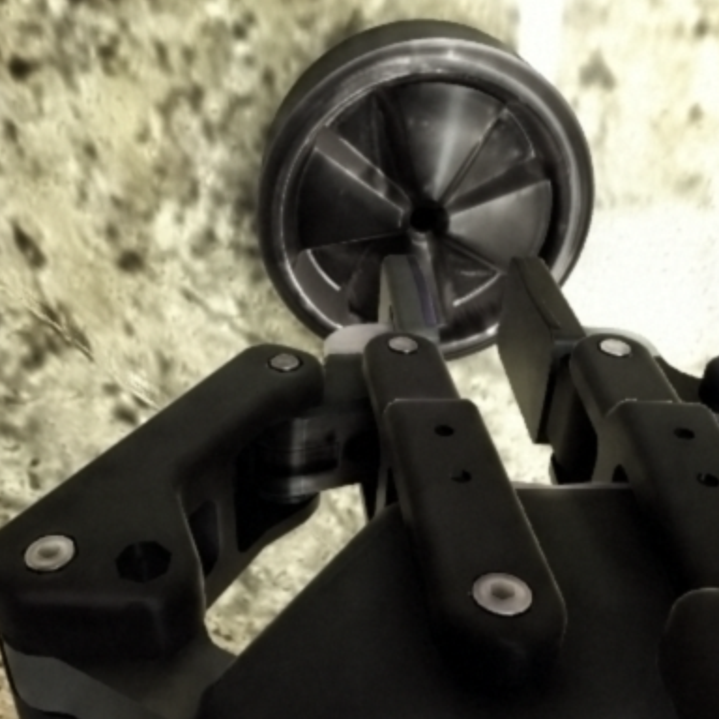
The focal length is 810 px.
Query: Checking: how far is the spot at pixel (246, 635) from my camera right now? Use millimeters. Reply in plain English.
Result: From where the picture was taken, the spot at pixel (246, 635) is about 323 mm away.
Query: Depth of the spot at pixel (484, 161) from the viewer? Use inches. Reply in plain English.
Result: The estimated depth of the spot at pixel (484, 161) from the camera is 8.2 in.
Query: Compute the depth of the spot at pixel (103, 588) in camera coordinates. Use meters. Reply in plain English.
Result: Relative to the camera, the spot at pixel (103, 588) sits at a depth of 0.078 m.
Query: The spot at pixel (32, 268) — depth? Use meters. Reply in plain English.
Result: The camera is separated from the spot at pixel (32, 268) by 0.240 m.
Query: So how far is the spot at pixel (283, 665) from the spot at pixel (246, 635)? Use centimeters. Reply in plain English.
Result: The vector from the spot at pixel (283, 665) to the spot at pixel (246, 635) has a length of 26.5 cm.
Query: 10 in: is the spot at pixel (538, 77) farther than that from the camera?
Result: no
